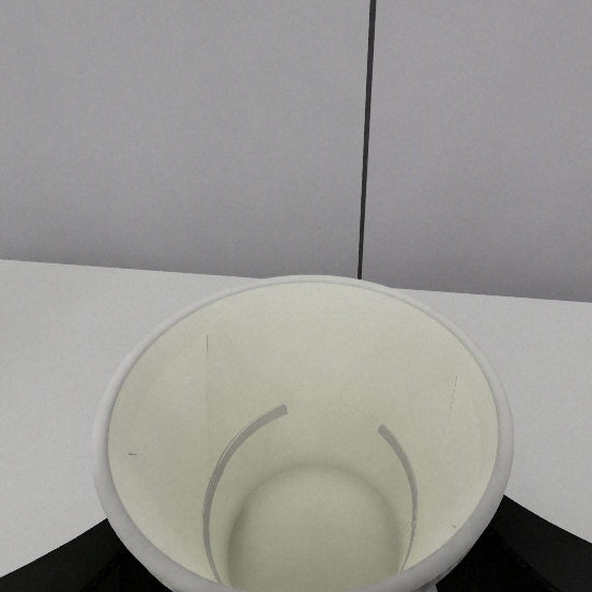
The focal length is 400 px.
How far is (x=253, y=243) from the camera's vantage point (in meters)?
0.347

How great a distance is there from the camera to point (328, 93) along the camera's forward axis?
0.280m

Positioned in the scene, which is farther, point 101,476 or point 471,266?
point 471,266

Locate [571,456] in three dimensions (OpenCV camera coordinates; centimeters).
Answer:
(13.3, 7.9, 17.0)

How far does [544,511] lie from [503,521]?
12.4 cm

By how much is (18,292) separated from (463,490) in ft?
1.083

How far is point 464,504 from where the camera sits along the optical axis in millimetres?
60

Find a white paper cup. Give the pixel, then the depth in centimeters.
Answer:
(358,410), 11.5 centimeters

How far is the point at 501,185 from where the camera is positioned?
288 mm

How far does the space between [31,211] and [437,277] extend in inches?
13.00

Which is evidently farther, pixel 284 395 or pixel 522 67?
pixel 522 67

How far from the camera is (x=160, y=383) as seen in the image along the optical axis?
8.6 centimetres

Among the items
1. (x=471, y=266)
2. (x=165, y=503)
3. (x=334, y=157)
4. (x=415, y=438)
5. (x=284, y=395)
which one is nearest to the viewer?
(x=165, y=503)

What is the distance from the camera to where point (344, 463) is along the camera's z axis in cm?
13.2

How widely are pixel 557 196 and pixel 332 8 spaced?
186 mm

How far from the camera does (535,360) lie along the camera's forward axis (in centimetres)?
22.2

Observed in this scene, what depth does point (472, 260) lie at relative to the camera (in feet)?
1.060

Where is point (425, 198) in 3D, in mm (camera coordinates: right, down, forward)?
(98, -65, 305)
